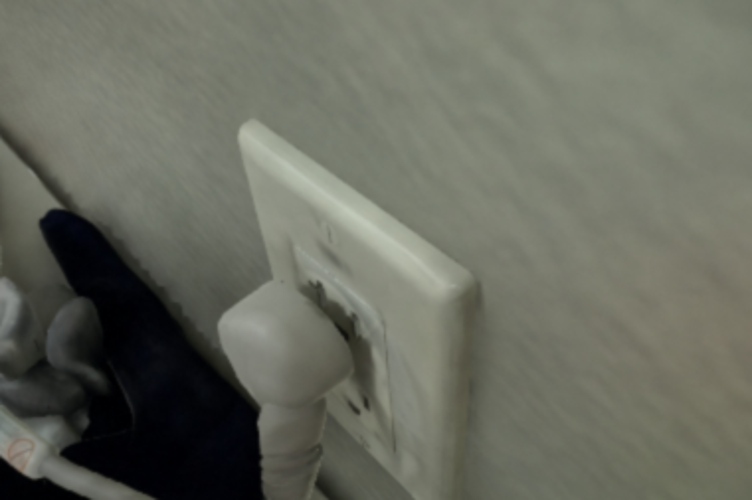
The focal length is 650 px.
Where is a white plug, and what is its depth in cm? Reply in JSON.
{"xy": [283, 321], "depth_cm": 14.1}
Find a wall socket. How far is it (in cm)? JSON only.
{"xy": [422, 336], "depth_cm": 13.4}
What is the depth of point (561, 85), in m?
0.083
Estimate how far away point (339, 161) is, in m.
0.137
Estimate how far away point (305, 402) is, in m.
0.148
